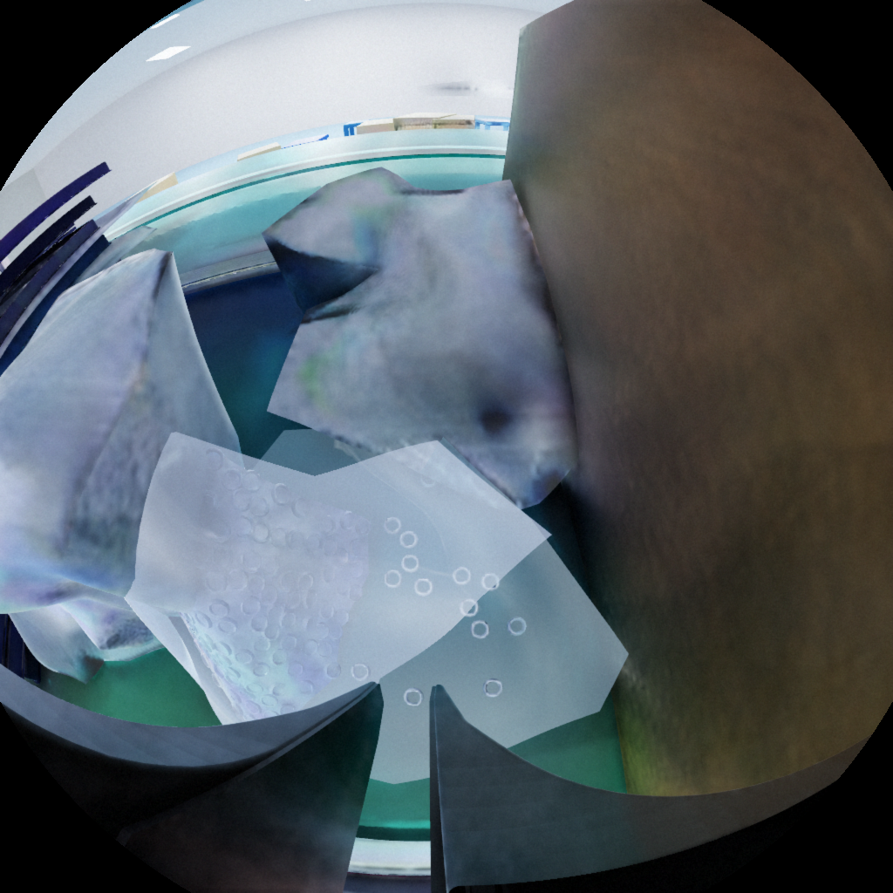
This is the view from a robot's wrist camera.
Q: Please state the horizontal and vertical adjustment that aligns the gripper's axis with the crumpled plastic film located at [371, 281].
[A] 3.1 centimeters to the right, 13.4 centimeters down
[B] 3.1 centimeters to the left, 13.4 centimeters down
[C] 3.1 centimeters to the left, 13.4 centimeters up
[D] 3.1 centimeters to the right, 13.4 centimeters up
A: C
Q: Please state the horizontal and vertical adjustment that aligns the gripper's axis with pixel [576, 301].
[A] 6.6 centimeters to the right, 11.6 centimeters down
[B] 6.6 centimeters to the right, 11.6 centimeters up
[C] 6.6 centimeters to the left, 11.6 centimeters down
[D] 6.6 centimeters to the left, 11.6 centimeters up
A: B
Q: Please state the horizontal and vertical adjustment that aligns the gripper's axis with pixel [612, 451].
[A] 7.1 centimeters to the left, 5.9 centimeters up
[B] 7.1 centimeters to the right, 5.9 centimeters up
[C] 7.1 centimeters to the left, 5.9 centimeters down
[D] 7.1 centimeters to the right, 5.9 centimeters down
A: B
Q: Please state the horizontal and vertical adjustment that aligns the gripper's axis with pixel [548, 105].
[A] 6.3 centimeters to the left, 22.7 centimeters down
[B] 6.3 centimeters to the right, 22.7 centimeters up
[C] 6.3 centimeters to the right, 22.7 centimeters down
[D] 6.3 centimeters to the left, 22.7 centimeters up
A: B
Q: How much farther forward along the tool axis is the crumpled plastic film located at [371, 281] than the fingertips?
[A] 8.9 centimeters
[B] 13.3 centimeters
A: B
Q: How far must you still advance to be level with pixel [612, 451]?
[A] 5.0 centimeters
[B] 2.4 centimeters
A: A
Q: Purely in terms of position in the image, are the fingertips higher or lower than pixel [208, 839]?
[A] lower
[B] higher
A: B
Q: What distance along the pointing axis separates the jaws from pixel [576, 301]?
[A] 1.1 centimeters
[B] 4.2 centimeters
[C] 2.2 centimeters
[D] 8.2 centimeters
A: D
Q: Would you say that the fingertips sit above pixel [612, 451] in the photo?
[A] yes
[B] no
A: B
